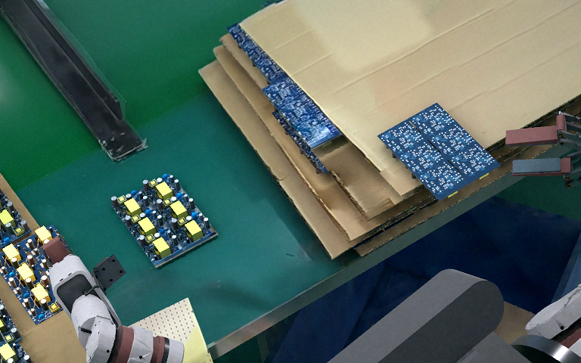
Q1. I want the one farther from the camera, the long black bracket near 86,98 or the circuit board panel near 465,159.
A1. The long black bracket sits farther back.

Q2. Estimate the distance between the camera and the point at 294,210.
A2. Depth: 1.92 m.

Q3. From the viewpoint of this shot, is the point at 10,324 under 0.8 m away? Yes or no?
A3. no

Q4. I want to know how far the point at 112,32 is from the camera.
A4. Around 2.18 m.

Q5. how far away is the point at 429,352 from the camera in this shot
A5. Close to 1.00 m.

Q6. Looking at this photo, what's the depth of the point at 535,99?
A6. Close to 1.87 m.

Q7. i need the depth for the point at 94,128
A7. Looks like 2.03 m.

